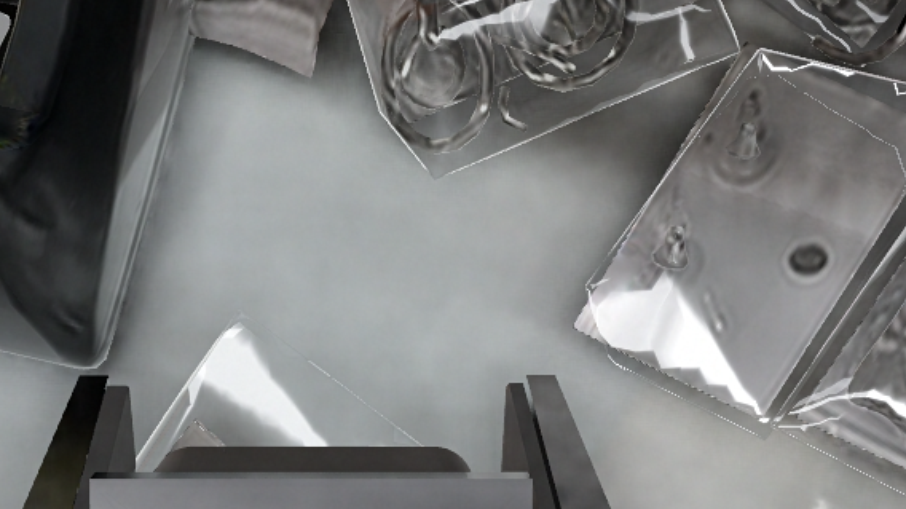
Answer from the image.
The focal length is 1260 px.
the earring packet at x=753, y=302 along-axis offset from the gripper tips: 0.024 m
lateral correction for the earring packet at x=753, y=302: 0.068 m right
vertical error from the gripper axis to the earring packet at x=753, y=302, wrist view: 0.006 m up
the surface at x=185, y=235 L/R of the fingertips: Left
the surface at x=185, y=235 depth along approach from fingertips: 0.050 m
